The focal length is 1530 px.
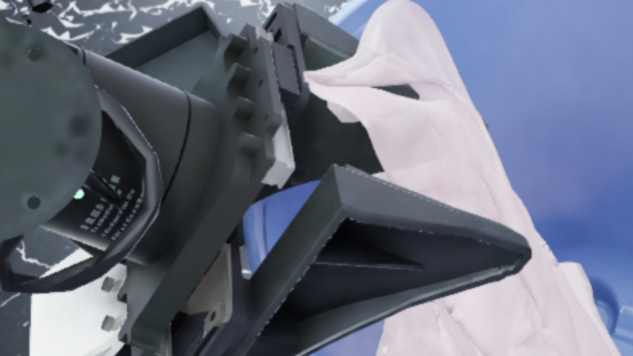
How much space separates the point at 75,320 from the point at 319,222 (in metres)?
0.12

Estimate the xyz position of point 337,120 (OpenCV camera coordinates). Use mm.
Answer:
(7, -20, 539)

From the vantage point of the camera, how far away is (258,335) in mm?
472

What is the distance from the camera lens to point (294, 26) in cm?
52.4

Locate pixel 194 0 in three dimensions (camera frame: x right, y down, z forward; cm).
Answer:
(-7.9, -11.5, 98.9)

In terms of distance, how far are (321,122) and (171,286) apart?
90mm

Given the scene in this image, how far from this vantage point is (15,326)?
87.8 cm

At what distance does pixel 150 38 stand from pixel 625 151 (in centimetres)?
34.0

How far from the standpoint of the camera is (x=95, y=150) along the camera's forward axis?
40.0cm

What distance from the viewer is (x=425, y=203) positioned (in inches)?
18.67

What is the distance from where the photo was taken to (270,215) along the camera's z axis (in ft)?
1.96

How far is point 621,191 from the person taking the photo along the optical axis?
759 millimetres

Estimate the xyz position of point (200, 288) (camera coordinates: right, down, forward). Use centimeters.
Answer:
(-3.8, 3.6, 50.5)

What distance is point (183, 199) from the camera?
18.80 inches

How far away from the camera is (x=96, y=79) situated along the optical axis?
472mm
